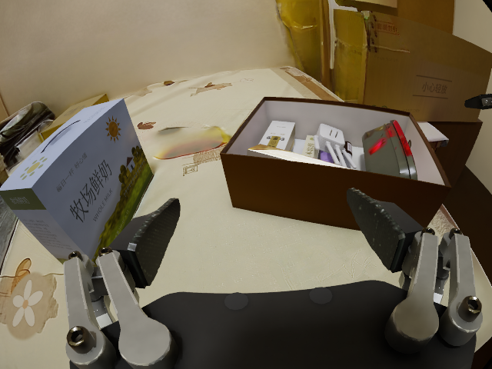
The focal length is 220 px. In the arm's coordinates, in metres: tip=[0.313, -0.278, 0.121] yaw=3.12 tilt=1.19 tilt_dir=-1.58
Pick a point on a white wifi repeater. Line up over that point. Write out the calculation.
White wifi repeater: pixel (334, 144)
Going straight down, the gripper lands at: (269, 298)
Offset right in the image ≈ 0.152 m
Offset up in the image ≈ 0.262 m
Image right, in the arm's axes = (cos(yaw), sin(yaw)) = (cos(3.12), sin(3.12)) = (-1.000, 0.022)
Image up, in the arm's axes = (-sin(yaw), cos(yaw)) = (-0.022, -1.000)
Move = offset right × image right + offset up × image up = 0.152 × (-1.000, 0.022) + 0.262 × (-0.022, -1.000) = (-0.158, -0.259) m
Goal = tip + move = (0.313, -0.278) + (-0.158, -0.259) = (0.155, -0.537) m
Length of the move = √((-0.158)² + (-0.259)²) = 0.303 m
Already lined up (within 0.02 m)? 0.303 ≥ 0.02, so no
